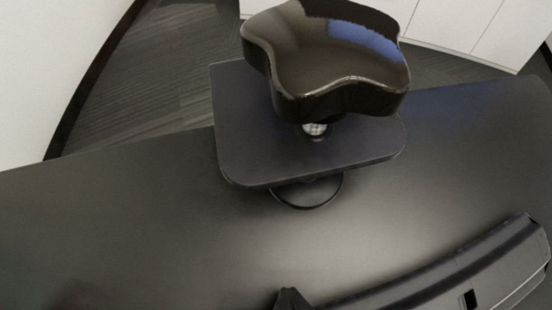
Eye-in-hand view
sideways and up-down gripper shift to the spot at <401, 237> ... 61 millimetres right, 3 millimetres up
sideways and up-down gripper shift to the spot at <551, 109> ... 262 millimetres right, 56 millimetres up
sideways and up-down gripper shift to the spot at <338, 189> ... 28 millimetres right, 22 millimetres up
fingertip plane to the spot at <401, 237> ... 26 millimetres
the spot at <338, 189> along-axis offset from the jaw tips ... 45 millimetres
